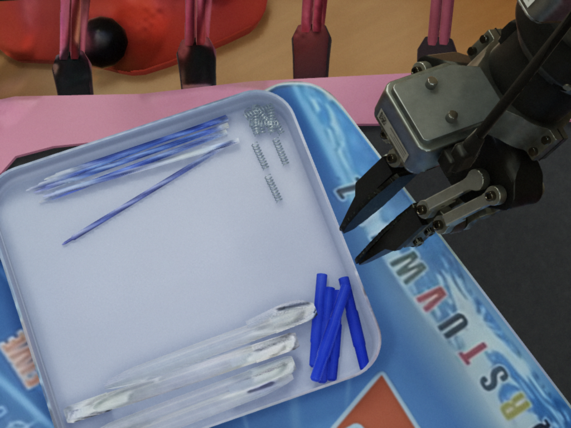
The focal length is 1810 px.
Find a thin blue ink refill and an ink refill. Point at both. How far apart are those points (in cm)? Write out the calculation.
Thin blue ink refill: at (161, 161), depth: about 107.2 cm
Ink refill: at (124, 161), depth: about 107.6 cm
Difference across the image: about 2.3 cm
Depth difference = 107.6 - 107.2 = 0.4 cm
Straight-line distance = sqrt(difference across the image^2 + depth difference^2) = sqrt(2.3^2 + 0.4^2) = 2.3 cm
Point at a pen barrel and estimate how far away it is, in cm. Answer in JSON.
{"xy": [274, 370], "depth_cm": 101.8}
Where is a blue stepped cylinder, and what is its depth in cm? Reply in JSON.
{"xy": [351, 316], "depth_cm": 103.7}
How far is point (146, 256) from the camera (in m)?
1.06
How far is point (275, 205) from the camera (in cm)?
106.7
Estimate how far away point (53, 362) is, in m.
1.04
